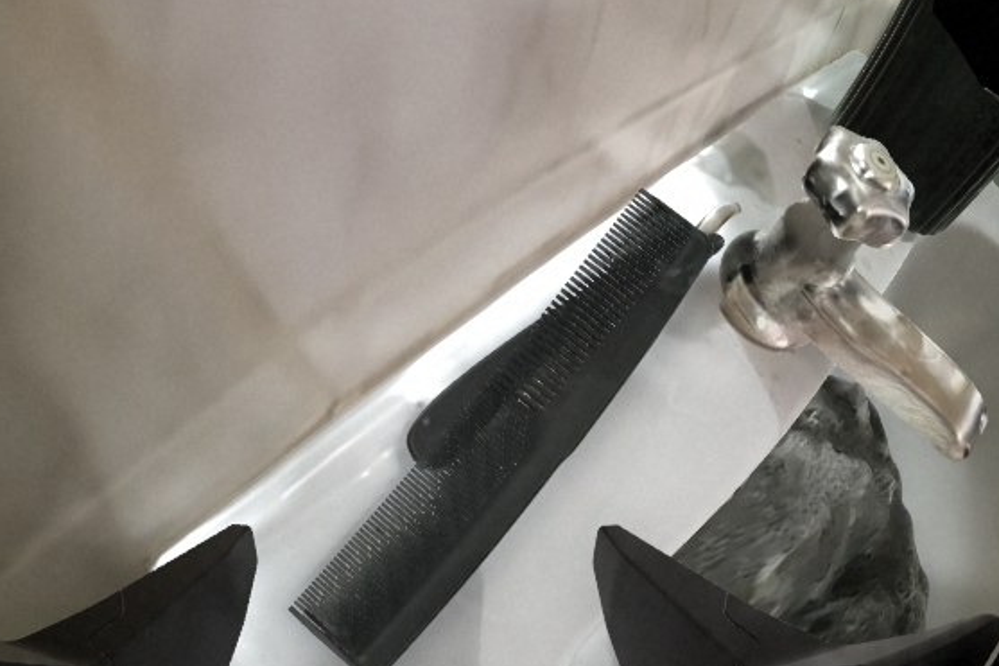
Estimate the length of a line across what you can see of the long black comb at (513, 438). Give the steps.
Actual span ≈ 3.0 cm
Endpoints: (470, 401), (553, 472)
Span in pixels = √((553 - 470)² + (472 - 401)²) = 109 px
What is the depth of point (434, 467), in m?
0.147
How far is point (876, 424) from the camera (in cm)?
24.0
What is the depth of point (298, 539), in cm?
14.9
